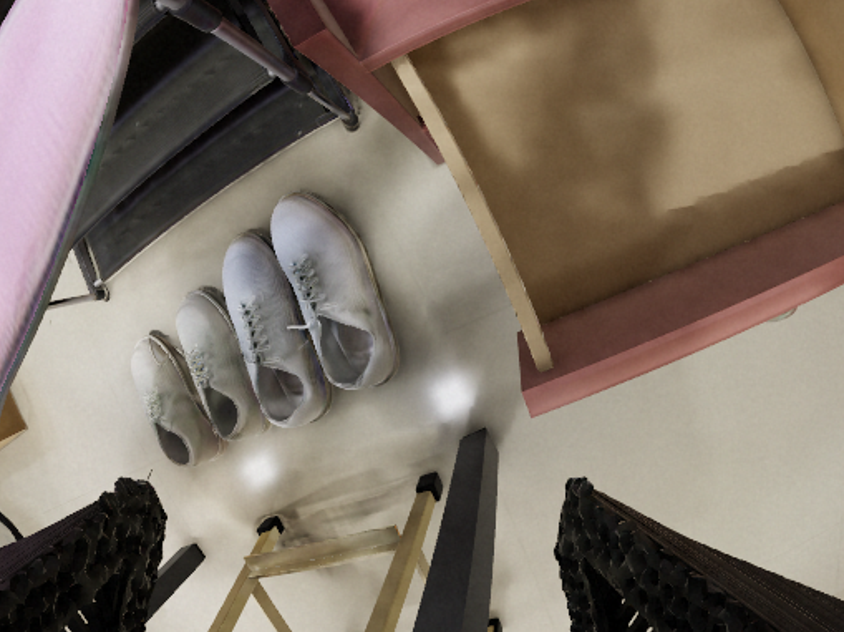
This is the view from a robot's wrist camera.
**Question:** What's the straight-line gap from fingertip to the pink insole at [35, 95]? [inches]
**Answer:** Roughly 5.1 in

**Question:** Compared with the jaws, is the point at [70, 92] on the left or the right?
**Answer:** Left

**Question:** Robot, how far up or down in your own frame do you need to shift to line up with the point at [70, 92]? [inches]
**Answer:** 3.6 in up

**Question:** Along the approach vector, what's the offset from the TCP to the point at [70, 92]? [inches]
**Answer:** Roughly 1.1 in

